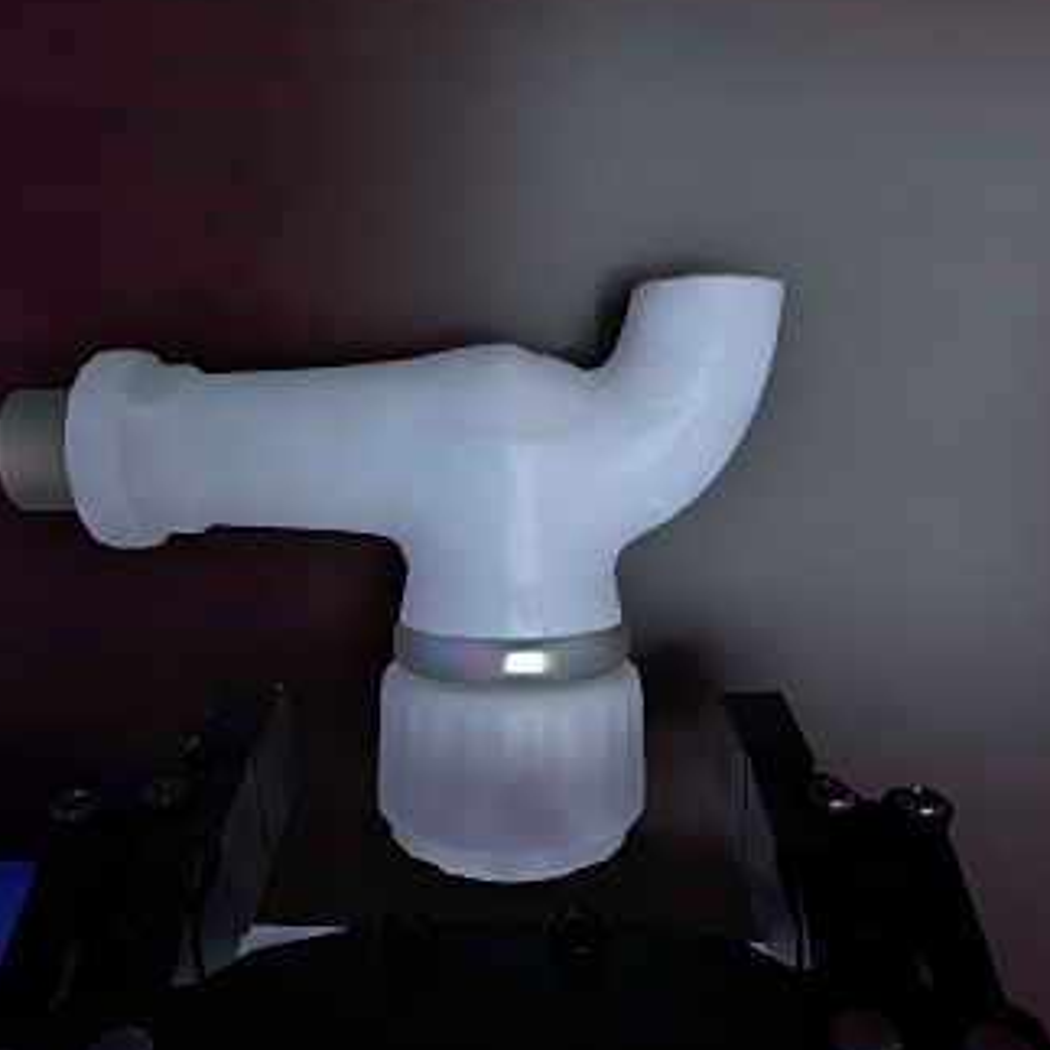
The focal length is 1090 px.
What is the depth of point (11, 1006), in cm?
9.7
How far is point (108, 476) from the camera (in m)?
0.144
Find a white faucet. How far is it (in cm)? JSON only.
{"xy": [495, 544], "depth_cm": 14.1}
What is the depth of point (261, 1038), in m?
0.090
